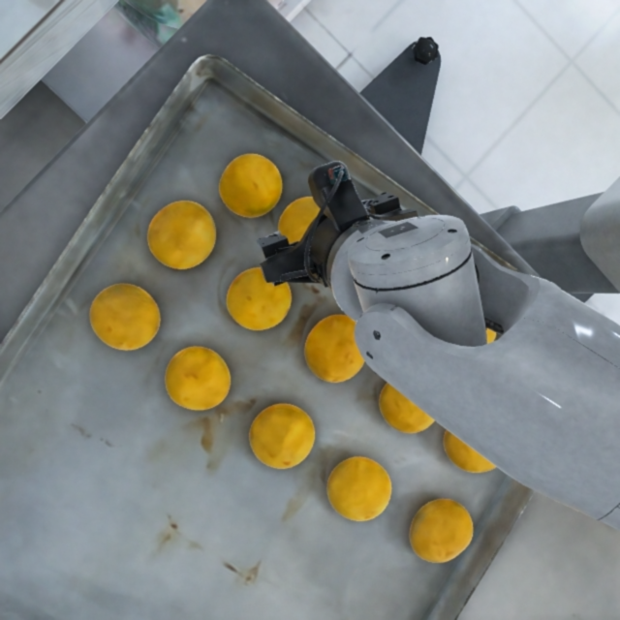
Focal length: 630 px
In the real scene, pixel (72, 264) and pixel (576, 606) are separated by 28.7 inches, point to point.
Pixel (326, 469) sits 28.7 inches from the camera.
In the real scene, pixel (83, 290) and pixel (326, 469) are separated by 13.3 inches, point to point.
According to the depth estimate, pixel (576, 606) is 31.0 inches from the camera.
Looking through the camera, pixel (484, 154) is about 66.9 inches away.
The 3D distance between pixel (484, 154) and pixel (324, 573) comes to 50.8 inches.
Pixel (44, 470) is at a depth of 26.7 inches.
